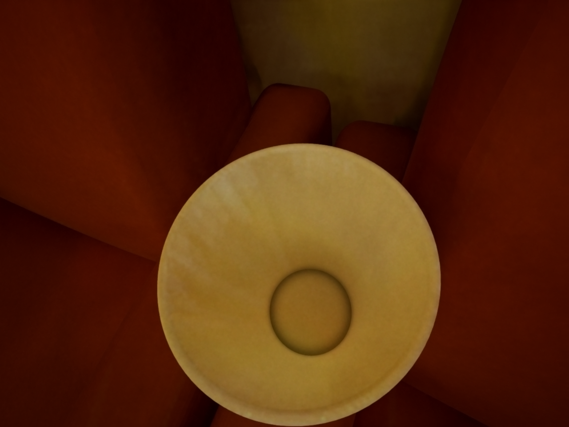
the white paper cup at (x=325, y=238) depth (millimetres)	155
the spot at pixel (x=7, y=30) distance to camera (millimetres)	148
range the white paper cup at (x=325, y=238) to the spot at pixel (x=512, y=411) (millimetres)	150
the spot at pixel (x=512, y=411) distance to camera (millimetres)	162
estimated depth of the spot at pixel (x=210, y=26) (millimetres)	185
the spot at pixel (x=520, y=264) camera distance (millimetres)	98
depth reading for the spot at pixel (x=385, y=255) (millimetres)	113
